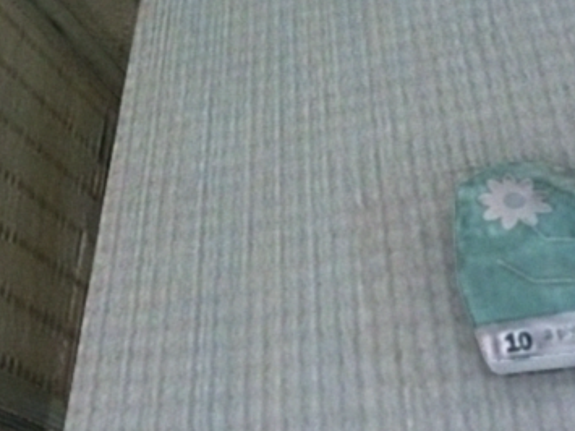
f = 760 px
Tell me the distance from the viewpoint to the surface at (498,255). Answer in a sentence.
The camera is 284 mm from the surface at (498,255).
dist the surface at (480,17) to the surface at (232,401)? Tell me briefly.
Approximately 218 mm.
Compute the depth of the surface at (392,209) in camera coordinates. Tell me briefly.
Looks like 335 mm.
